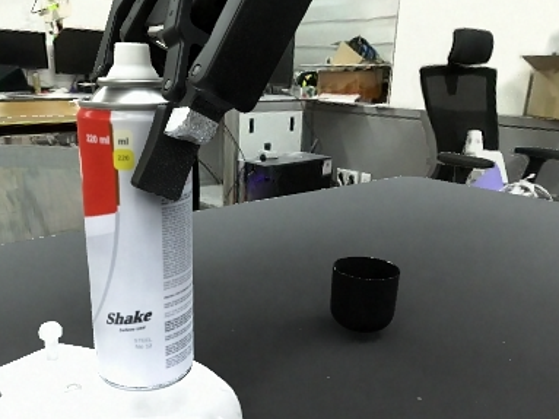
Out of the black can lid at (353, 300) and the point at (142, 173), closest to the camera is the point at (142, 173).
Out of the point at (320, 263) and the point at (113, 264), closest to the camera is the point at (113, 264).
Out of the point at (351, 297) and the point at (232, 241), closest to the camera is the point at (351, 297).
